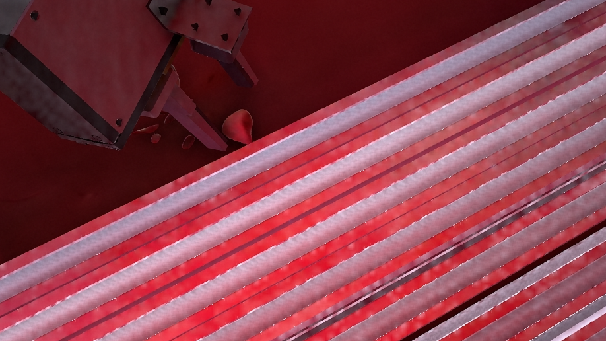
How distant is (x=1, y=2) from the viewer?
0.318 meters

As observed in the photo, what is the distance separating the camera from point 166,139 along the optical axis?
0.487 metres

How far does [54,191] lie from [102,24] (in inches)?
6.34

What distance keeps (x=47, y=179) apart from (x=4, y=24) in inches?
7.03

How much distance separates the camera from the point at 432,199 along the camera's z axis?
435 millimetres

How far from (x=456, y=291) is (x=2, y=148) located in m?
0.289

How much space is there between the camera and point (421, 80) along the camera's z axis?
1.556 feet

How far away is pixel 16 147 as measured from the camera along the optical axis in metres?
0.477

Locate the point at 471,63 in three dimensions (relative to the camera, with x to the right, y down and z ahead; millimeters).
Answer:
(106, -68, 481)

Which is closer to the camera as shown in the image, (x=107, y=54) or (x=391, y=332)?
(x=107, y=54)

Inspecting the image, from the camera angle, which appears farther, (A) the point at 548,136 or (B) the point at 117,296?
(A) the point at 548,136

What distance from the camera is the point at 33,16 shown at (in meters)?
0.311

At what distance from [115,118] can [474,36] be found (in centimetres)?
23.3

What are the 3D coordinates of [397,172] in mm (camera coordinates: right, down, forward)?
(55, 1, 439)

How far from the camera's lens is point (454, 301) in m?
0.421

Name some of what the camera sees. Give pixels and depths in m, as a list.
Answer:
- garlic clove [234,131]: 0.479 m
- long ribbed slab [597,254]: 0.438 m

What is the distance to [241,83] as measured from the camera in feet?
1.578

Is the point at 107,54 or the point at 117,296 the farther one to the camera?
the point at 117,296
